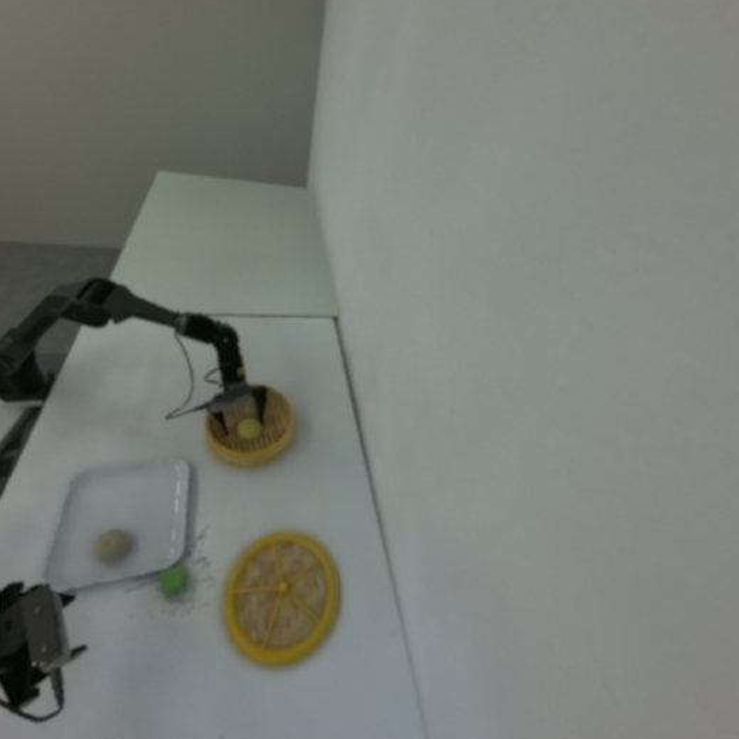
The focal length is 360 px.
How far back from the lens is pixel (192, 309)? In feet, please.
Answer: 3.8 ft
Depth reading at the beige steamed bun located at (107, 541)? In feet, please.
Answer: 2.1 ft
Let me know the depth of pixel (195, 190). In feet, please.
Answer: 5.7 ft
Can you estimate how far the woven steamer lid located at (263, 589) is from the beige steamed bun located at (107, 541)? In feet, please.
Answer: 1.0 ft
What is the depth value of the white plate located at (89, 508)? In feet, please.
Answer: 2.3 ft
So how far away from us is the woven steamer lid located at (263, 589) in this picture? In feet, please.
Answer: 2.2 ft
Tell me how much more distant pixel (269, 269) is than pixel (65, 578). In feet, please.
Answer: 2.6 ft
